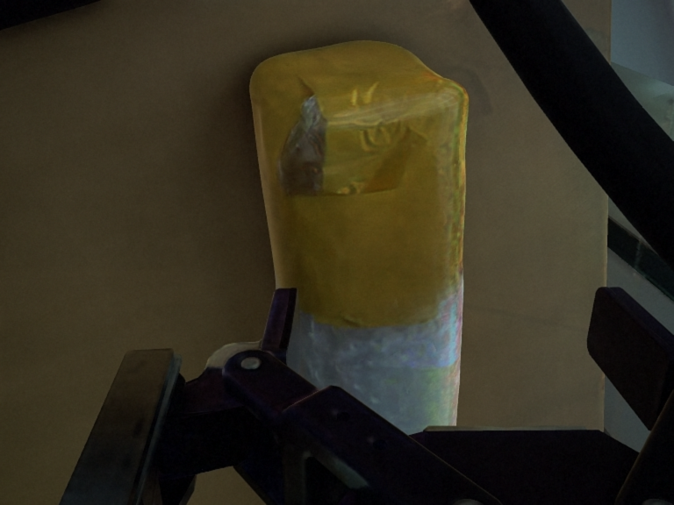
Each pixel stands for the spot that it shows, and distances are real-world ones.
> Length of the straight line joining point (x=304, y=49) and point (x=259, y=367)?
12.5 centimeters
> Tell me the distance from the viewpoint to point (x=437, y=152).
15.8 centimeters
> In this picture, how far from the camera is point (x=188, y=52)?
18.3 centimeters
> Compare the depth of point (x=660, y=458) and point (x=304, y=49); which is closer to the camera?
Point (x=660, y=458)
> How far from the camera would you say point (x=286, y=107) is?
15.3 centimeters
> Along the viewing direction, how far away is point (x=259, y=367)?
11.2 centimeters
